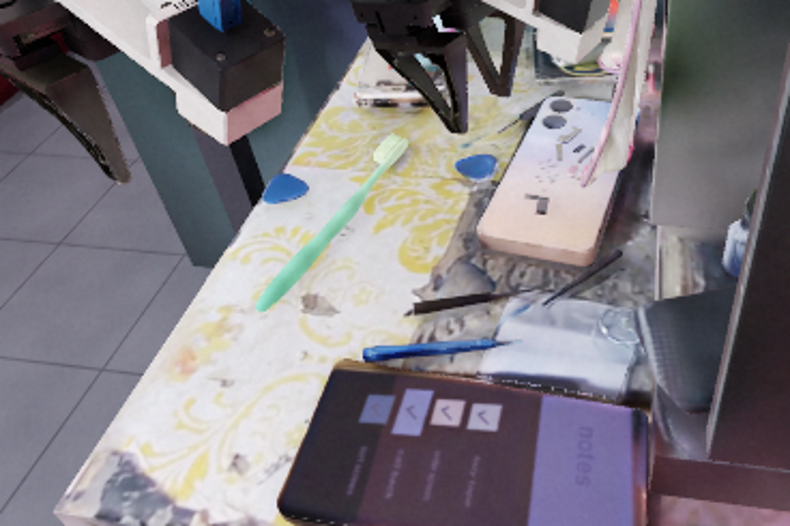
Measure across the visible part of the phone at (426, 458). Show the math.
Actual span ≈ 16.5 cm
Endpoints: (302, 438), (648, 495)
Span in the image = √((648 − 302)² + (495 − 438)²) = 351 px
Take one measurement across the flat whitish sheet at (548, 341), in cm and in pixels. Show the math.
Actual span ≈ 7.7 cm
Endpoints: (494, 332), (632, 356)
Span in the image = √((632 − 494)² + (356 − 332)²) = 140 px
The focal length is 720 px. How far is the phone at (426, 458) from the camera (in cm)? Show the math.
Depth = focal length × actual span ÷ span in the image = 720 × 16.5 ÷ 351 = 33.8 cm
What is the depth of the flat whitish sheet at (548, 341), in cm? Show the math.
Depth = focal length × actual span ÷ span in the image = 720 × 7.7 ÷ 140 = 39.6 cm
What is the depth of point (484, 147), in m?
0.541
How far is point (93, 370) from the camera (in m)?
1.323
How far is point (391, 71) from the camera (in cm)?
60.1
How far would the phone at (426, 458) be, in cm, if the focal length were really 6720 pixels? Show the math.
Depth = focal length × actual span ÷ span in the image = 6720 × 16.5 ÷ 351 = 315.9 cm
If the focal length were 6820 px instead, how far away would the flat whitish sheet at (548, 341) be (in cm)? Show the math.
Depth = focal length × actual span ÷ span in the image = 6820 × 7.7 ÷ 140 = 375.1 cm
